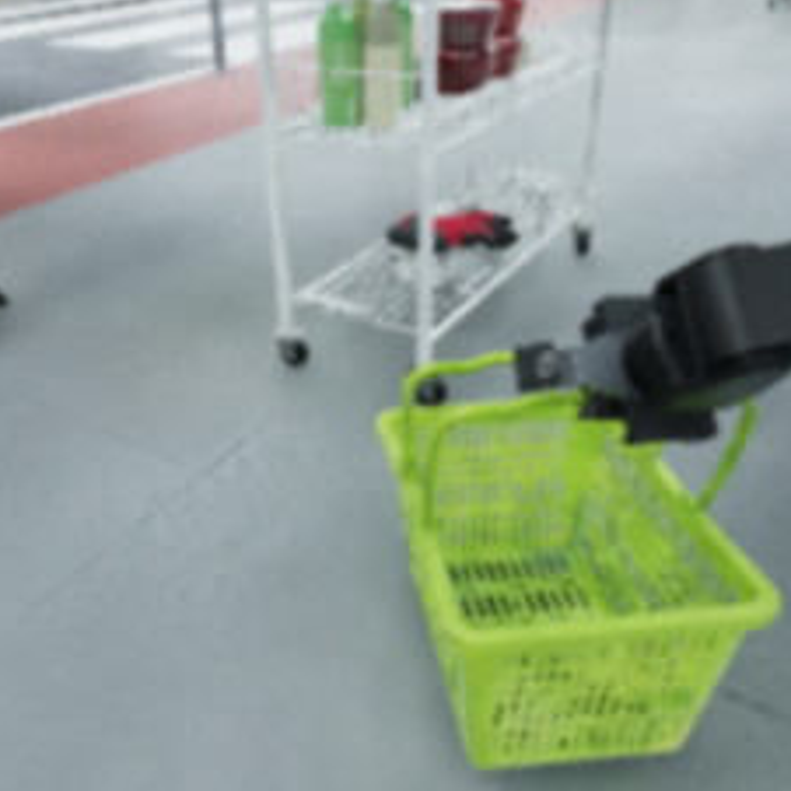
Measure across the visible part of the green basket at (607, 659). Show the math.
Real size ~ 29.2 cm
Edges: (413, 571), (727, 535)
Size in the image = sqrt((727 - 413)**2 + (571 - 535)**2) = 316 px
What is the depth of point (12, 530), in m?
1.016
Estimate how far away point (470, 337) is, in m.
1.407
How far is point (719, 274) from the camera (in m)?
0.456
